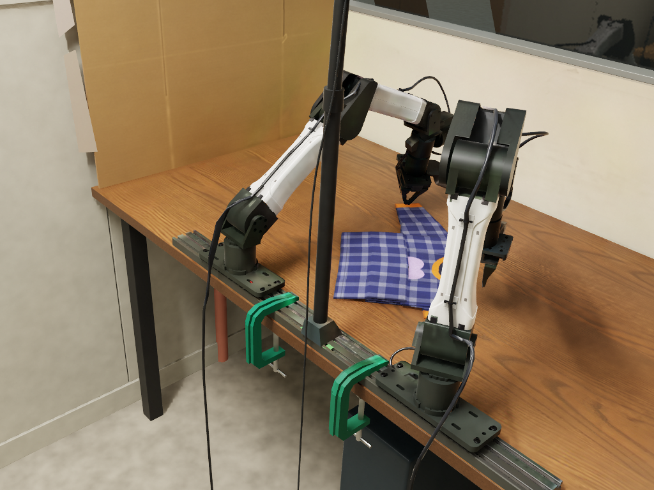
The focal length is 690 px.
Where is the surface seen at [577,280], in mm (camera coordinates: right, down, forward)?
(526, 74, 1440)

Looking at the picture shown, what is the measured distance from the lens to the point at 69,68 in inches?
60.56

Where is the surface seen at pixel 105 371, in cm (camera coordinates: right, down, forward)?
(-64.1, 36.5, 198.7)

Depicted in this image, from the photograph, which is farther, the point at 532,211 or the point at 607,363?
the point at 532,211

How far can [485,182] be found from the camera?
0.882 meters

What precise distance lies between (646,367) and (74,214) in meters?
1.330

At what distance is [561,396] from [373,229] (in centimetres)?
61.5

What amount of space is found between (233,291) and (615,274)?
0.811 metres

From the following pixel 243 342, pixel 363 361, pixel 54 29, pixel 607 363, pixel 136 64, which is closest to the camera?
pixel 363 361

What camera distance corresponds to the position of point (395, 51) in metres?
1.901

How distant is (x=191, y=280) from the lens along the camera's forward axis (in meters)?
2.075

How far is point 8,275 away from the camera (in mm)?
1662

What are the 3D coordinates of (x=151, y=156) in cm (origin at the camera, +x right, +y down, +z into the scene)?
(-45.3, -22.9, 177.5)

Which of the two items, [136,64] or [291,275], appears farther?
[136,64]

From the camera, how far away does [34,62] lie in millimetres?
1503

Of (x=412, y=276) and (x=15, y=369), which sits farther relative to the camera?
(x=15, y=369)

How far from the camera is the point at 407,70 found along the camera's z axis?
6.201 ft

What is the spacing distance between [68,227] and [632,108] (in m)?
1.348

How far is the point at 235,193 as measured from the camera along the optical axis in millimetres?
1724

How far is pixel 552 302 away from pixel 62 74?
117.7cm

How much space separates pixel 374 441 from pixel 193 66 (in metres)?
1.024

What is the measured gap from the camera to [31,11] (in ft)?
4.781

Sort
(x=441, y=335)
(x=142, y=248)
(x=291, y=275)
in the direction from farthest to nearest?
(x=142, y=248), (x=291, y=275), (x=441, y=335)
